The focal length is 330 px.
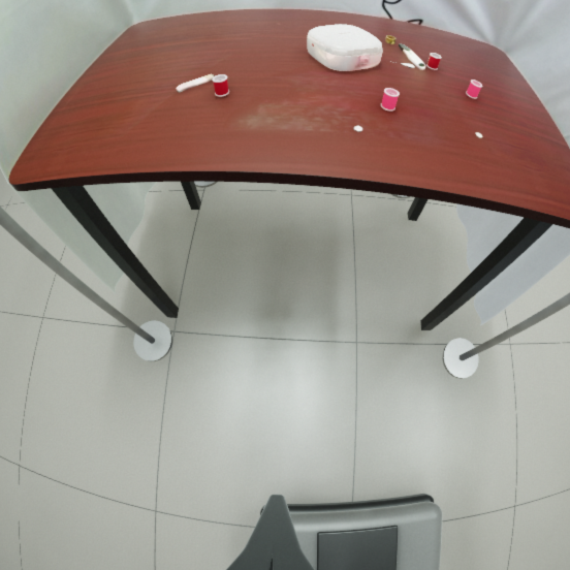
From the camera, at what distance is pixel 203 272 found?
3.758 ft

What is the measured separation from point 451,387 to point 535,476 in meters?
0.510

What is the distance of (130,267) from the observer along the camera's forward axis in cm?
73.9

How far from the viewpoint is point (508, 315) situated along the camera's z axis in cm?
105.7

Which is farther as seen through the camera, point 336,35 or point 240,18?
point 240,18

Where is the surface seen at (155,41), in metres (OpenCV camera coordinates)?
(-0.287, -0.537, 0.555)

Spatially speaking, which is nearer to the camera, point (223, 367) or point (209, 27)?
point (209, 27)

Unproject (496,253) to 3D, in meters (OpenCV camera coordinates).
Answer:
(0.454, -0.070, 0.612)

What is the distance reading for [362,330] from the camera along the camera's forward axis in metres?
1.049

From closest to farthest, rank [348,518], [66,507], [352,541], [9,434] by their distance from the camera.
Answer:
[352,541]
[348,518]
[66,507]
[9,434]

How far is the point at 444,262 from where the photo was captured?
115.1 centimetres

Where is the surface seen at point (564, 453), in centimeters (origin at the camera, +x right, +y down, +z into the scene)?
(105.5, 63.3, 81.8)

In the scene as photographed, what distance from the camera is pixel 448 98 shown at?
0.445 meters

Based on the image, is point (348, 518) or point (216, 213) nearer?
point (348, 518)

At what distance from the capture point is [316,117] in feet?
1.347

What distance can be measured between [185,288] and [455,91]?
3.243 ft

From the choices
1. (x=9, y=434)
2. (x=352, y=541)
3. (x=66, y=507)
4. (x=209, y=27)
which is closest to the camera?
(x=209, y=27)

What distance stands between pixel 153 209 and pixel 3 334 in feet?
2.841

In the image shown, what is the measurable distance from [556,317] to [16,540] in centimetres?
235.2

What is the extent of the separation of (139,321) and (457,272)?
3.840 feet

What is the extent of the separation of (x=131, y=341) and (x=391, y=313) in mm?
890

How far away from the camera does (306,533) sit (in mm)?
631

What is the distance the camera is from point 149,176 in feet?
1.246
